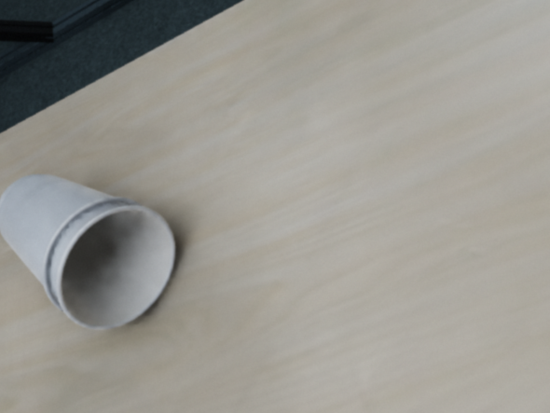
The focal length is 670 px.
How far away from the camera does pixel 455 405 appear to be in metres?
0.370

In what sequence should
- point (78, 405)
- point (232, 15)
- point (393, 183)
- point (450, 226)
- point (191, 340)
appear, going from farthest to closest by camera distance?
point (232, 15) > point (78, 405) > point (191, 340) > point (393, 183) > point (450, 226)

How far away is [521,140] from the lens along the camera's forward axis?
39.6cm

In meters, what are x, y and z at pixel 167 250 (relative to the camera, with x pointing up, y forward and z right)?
(-0.032, 0.489, -0.077)

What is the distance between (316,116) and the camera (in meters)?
0.475

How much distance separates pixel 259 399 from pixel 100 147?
0.861 feet

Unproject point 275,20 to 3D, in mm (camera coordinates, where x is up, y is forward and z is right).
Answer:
(146, 521, 1)

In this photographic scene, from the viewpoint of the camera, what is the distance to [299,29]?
0.506m

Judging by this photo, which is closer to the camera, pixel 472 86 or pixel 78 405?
pixel 472 86

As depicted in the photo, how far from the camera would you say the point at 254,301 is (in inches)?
17.88

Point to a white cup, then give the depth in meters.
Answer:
(25,218), 0.478 meters

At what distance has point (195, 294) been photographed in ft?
1.575

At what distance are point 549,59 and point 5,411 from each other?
0.472 meters

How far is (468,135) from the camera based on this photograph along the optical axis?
414mm

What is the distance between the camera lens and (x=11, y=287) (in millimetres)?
573

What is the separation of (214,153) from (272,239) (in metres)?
0.091

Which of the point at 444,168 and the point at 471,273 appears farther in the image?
the point at 444,168

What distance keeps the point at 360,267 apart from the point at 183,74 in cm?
23.4
